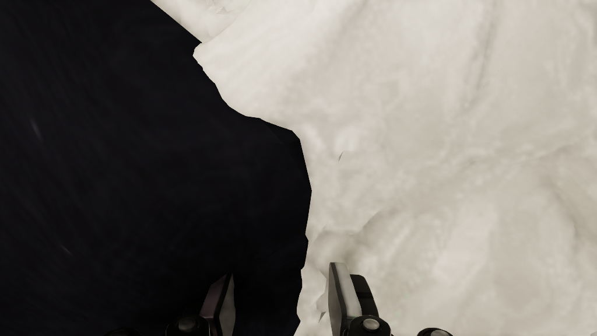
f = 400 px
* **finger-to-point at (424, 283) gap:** 7.8 cm
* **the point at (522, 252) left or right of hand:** Right
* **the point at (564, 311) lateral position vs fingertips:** 14.3 cm to the right
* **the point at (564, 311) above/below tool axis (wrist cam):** 3.8 cm down
